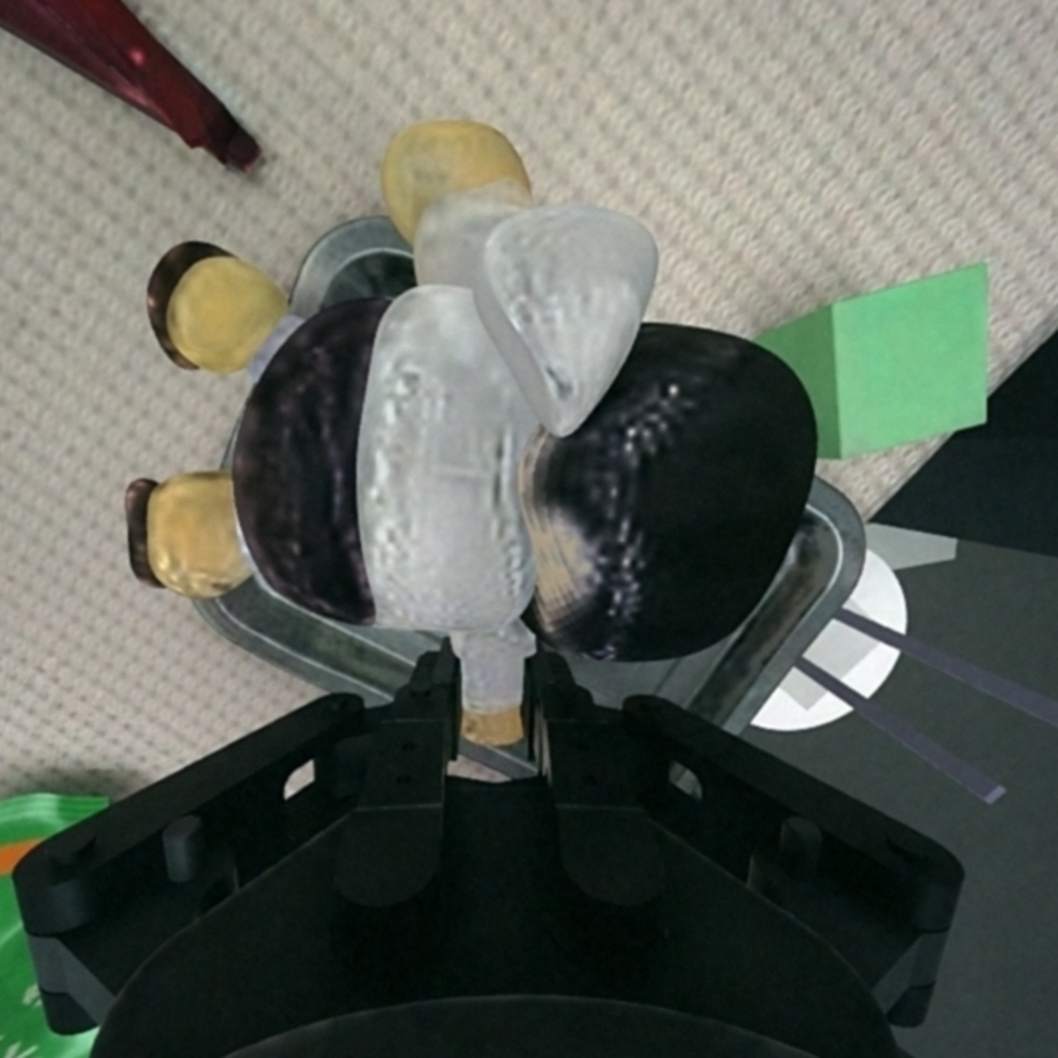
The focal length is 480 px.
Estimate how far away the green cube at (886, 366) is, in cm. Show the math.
True span ≈ 5.1 cm
Endpoints: (866, 293), (907, 443)
Apparent span = √((907 - 866)² + (443 - 293)²) = 156 px
Depth = focal length · true span / apparent span = 480 · 5.1 / 156 = 15.7 cm
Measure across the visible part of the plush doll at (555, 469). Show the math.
True span ≈ 16.2 cm
Endpoints: (152, 275), (775, 576)
Apparent span = √((775 - 152)² + (576 - 275)²) = 692 px
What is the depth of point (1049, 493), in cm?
33.8
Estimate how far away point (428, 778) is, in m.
0.07
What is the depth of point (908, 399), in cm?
16.0
